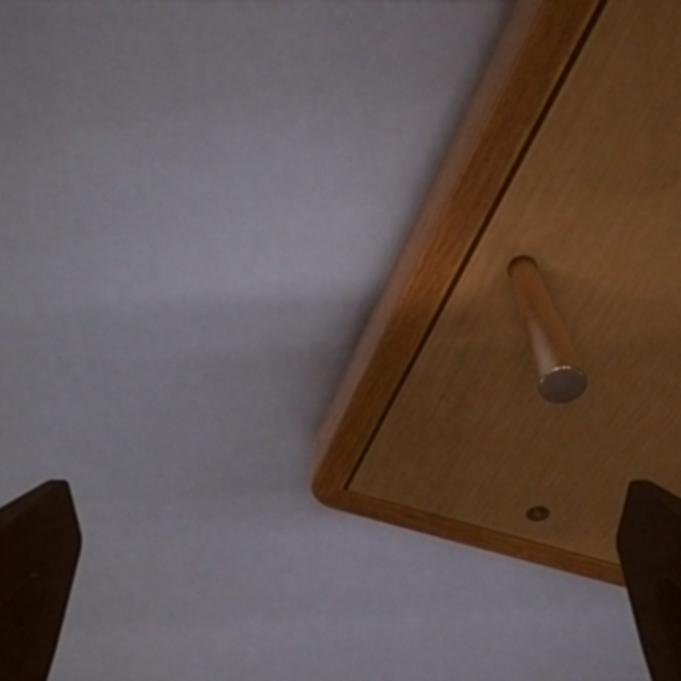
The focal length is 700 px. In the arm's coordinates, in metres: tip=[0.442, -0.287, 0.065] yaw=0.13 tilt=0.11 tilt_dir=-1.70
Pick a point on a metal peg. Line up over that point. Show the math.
Metal peg: at (544, 324)
Where the gripper would land: (356, 278)
Offset right in the picture ≈ 0.035 m
Offset up in the picture ≈ 0.020 m (measured parallel to the ground, though from here the point appears below the landing spot)
Picture right, in the arm's axes = (cos(yaw), sin(yaw)) = (cos(0.13), sin(0.13)) = (0.992, 0.130)
Picture up, in the arm's axes = (-sin(yaw), cos(yaw)) = (-0.130, 0.992)
Move = offset right * picture right + offset up * picture up = 0.035 * (0.992, 0.130) + 0.020 * (-0.130, 0.992) = (0.032, 0.024) m
New position = tip + move = (0.442, -0.287) + (0.032, 0.024) = (0.474, -0.263) m
Length of the move = sqrt(0.032^2 + 0.024^2) = 0.040 m
Lined up before the move (within 0.02 m)? 0.040 >= 0.02, so no
